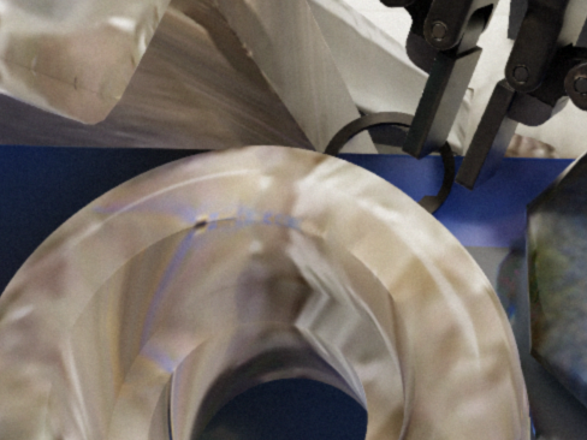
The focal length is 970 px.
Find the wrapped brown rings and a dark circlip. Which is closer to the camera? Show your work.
Wrapped brown rings: at (330, 236), depth ≈ 22.9 cm
Dark circlip: at (395, 117), depth ≈ 34.2 cm
Comparison: 22.9 < 34.2
Closer: wrapped brown rings
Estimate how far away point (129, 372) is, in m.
0.247
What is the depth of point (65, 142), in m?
0.413
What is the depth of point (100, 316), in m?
0.230
